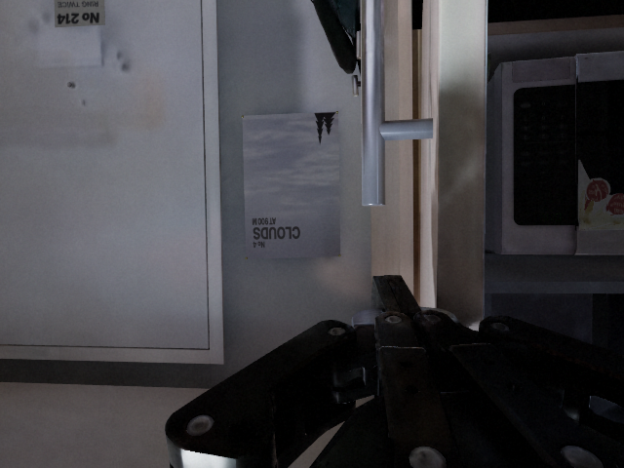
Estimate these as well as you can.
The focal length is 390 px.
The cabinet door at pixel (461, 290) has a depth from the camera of 5.7 inches.
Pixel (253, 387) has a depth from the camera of 3.6 inches.
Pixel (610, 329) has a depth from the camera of 26.4 inches.
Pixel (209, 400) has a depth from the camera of 3.4 inches.
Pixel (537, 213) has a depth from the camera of 21.9 inches.
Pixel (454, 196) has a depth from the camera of 5.7 inches.
